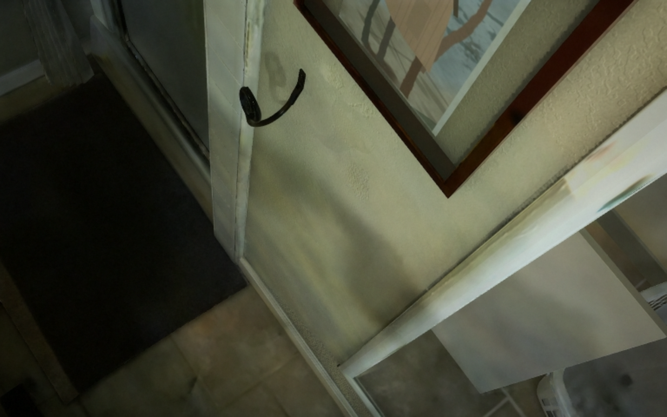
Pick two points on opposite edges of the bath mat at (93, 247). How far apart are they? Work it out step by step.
Actual size ≈ 89.1 cm
Edges: (9, 118), (156, 342)
Size in pixels = sqrt((156 - 9)^2 + (342 - 118)^2) = 268 px
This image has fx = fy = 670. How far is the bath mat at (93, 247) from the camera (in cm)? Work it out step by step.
Distance from the camera = focal length * actual size / size in pixels = 670 * 89.1 / 268 = 222.7 cm
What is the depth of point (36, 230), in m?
2.086
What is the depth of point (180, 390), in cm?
199.3
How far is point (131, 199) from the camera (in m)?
2.167
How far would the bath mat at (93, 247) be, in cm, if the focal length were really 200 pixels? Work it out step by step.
Distance from the camera = focal length * actual size / size in pixels = 200 * 89.1 / 268 = 66.5 cm
